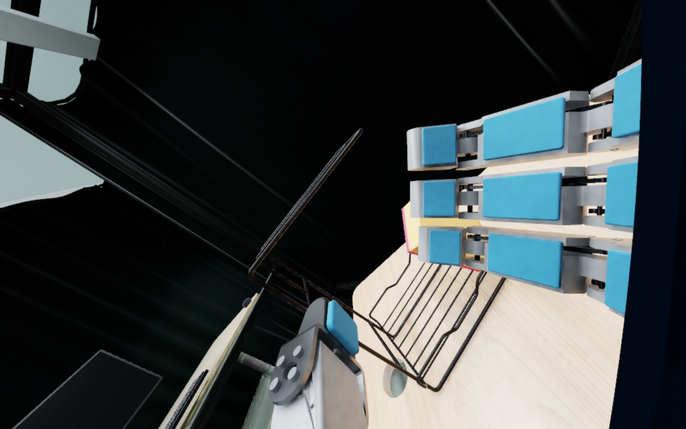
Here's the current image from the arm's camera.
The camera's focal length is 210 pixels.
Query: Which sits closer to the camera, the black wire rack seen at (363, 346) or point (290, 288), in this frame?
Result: The closer one is the black wire rack seen at (363, 346).
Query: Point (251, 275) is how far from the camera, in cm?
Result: Roughly 18.9 cm.
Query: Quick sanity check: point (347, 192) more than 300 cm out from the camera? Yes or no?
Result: No.
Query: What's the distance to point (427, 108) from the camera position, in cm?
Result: I'd estimate 123.7 cm.
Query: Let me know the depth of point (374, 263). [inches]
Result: The camera is 65.6 in from point (374, 263).
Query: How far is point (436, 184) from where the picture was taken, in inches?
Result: The depth is 5.1 in.
